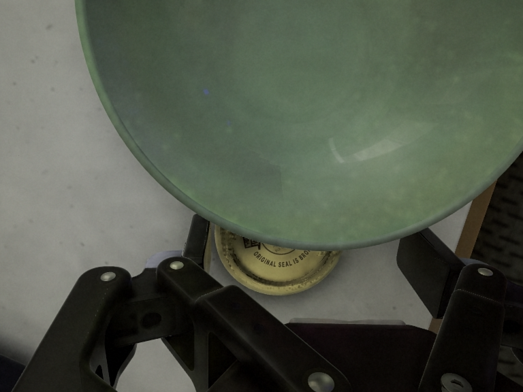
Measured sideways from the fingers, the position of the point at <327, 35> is 14 mm to the right.
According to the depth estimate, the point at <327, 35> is 180 mm from the camera.
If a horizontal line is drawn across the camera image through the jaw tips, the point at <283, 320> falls below it.
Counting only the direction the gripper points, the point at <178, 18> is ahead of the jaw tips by 24 mm.
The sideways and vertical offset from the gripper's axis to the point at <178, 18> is 53 mm to the left and 85 mm up.
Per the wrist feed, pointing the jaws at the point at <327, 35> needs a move up.
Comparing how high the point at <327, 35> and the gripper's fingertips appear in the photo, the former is higher.
